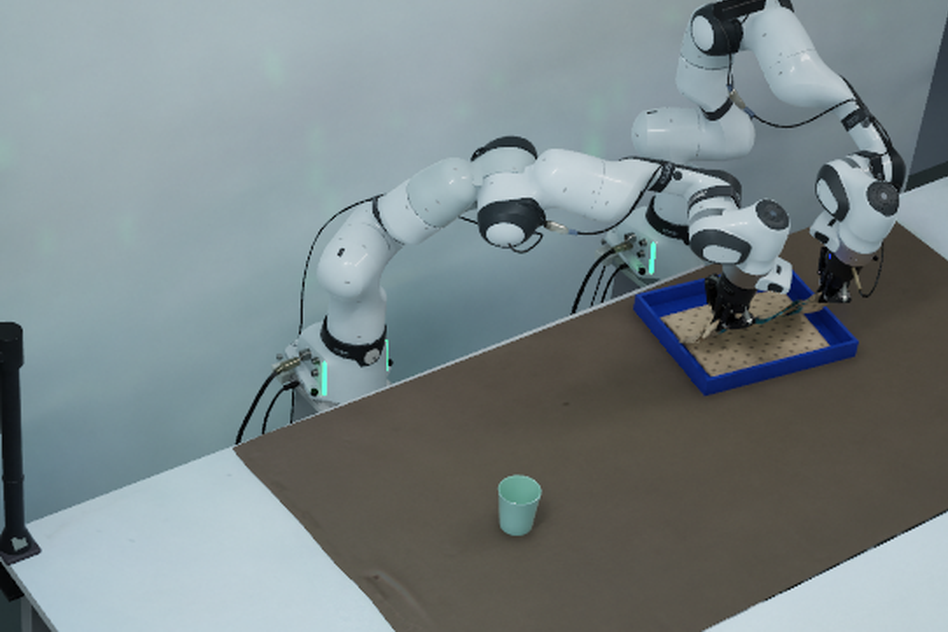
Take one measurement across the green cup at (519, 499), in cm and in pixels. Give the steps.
True size ≈ 10.4 cm
Edge pixels: (519, 476), (519, 535)
Size in pixels = 535 - 476 = 59 px
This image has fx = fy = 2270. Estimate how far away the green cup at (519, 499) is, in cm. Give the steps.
Distance from the camera = focal length × true size / size in pixels = 2270 × 10.4 / 59 = 400.1 cm
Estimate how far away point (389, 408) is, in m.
4.268
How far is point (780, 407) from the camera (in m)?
4.400
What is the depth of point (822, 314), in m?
4.616
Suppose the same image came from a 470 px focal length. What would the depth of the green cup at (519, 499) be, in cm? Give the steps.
Distance from the camera = focal length × true size / size in pixels = 470 × 10.4 / 59 = 82.8 cm
